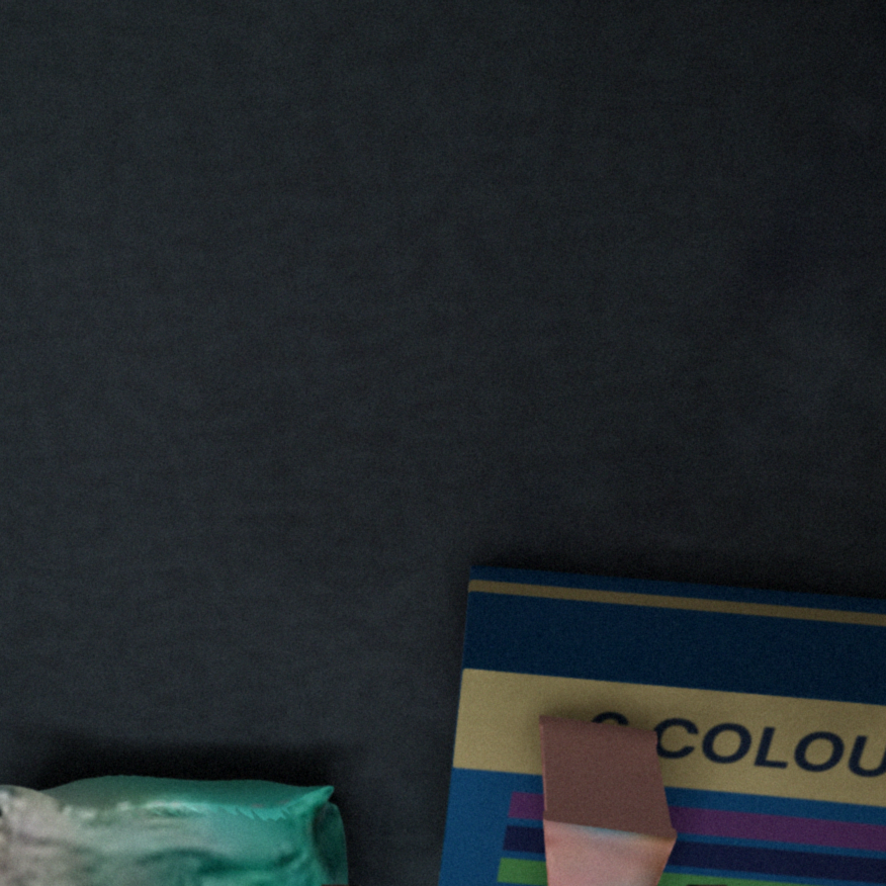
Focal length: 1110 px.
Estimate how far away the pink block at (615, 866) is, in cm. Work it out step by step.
Physical size ~ 2.4 cm
Edge pixels: (546, 866), (665, 866)
Size in pixels = 665 - 546 = 119 px
Depth = focal length * physical size / size in pixels = 1110 * 2.4 / 119 = 22.4 cm
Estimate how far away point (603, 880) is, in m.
0.23
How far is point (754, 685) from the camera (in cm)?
24.6
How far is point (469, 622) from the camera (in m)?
0.26
